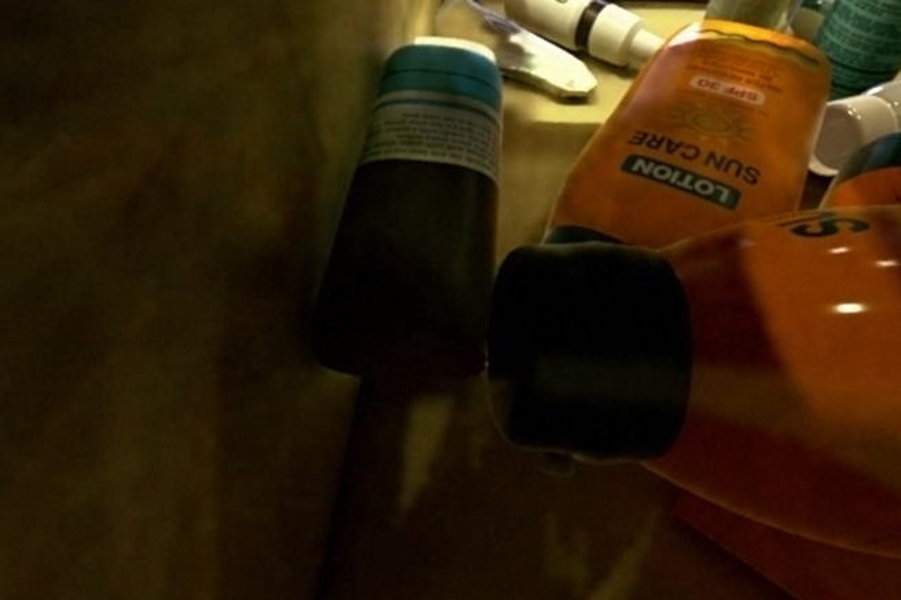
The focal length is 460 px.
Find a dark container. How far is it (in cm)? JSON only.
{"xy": [389, 297], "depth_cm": 10.1}
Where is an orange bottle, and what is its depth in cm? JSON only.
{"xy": [894, 317], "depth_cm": 5.4}
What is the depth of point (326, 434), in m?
0.117
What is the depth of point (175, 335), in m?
0.062
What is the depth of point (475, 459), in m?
0.132
